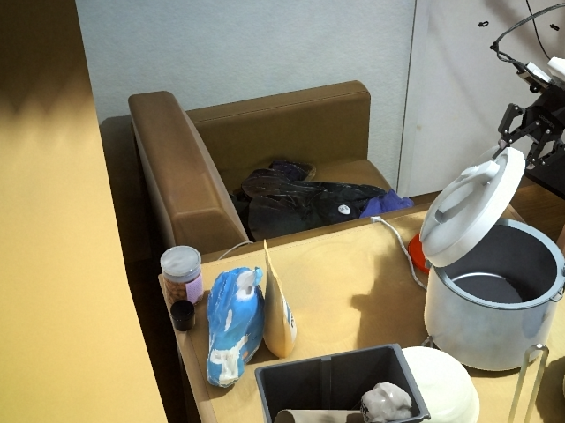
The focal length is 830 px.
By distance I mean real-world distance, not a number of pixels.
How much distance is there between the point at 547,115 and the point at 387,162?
1.48 metres

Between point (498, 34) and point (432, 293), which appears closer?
point (432, 293)

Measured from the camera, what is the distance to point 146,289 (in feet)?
9.69

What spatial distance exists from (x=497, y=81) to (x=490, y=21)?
0.871 feet

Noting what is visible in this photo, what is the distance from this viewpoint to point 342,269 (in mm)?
1913

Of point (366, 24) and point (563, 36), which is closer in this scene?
point (366, 24)

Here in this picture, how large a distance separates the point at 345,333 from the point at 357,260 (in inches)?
8.94

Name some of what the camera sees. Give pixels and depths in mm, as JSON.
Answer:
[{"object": "blue plastic bag", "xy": [226, 367], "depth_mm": 1609}, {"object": "jar", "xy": [191, 290], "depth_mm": 1794}, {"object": "brown paper pouch", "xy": [285, 335], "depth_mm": 1648}, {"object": "white rice cooker", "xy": [496, 287], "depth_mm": 1769}, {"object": "crumpled wrapper", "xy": [380, 411], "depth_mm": 1174}]

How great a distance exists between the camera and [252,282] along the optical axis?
5.227 ft

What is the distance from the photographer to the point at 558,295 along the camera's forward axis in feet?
5.19

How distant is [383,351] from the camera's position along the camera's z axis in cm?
128.2

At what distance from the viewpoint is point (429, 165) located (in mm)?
3232

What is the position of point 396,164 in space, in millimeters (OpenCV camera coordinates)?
(414, -171, 3012)

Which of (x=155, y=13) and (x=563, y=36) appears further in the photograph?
(x=563, y=36)

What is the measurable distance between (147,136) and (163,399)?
2.640ft

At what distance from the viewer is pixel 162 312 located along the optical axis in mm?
2868

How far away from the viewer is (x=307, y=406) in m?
1.33

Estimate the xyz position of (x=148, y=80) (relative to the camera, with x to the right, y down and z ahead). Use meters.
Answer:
(-0.401, -0.393, 2.488)
